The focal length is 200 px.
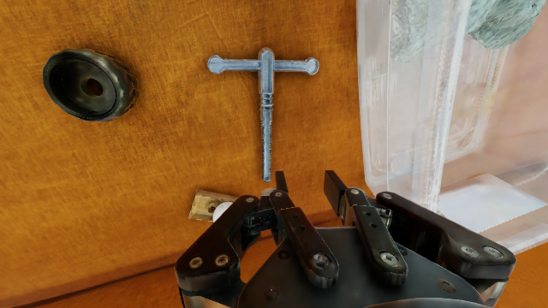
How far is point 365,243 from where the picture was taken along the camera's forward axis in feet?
0.27

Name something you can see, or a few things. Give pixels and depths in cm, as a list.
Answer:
- grey toy vice handle (215,62): 19.4 cm
- black toy wheel (70,89): 16.4 cm

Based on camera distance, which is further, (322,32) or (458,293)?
(322,32)

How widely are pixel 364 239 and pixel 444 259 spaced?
0.04m

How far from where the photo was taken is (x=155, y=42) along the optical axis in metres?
0.18

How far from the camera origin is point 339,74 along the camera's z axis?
228 mm

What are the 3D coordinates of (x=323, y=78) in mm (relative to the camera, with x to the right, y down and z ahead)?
(57, -87, 227)

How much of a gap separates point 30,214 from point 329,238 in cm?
32.6

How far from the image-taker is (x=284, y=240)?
0.296ft

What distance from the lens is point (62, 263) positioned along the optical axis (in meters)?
0.25

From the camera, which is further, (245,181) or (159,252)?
(159,252)

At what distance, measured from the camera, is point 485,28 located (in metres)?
0.22

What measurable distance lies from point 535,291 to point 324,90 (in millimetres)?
351

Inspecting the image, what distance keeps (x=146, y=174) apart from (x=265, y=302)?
0.22 meters

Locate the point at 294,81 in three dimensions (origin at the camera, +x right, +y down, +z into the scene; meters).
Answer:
(0.023, -0.082, 0.223)

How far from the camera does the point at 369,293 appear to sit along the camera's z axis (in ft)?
0.22

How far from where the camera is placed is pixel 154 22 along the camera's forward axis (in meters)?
0.18

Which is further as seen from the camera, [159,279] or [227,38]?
[159,279]
